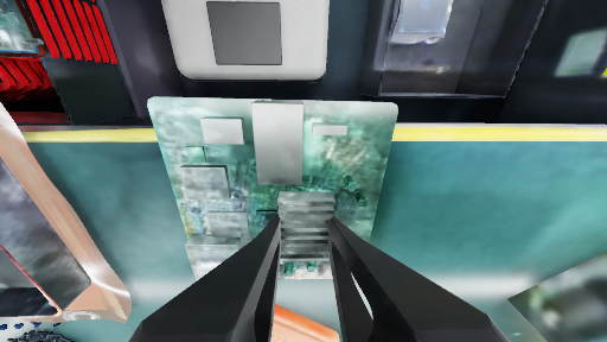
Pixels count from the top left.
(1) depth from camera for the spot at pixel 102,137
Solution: Approximately 4.4 in.
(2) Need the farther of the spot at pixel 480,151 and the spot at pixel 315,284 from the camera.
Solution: The spot at pixel 315,284 lies farther out.
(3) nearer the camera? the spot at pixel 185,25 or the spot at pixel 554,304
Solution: Going with the spot at pixel 554,304.
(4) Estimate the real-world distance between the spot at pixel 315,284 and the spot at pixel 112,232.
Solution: I get 6.7 in.
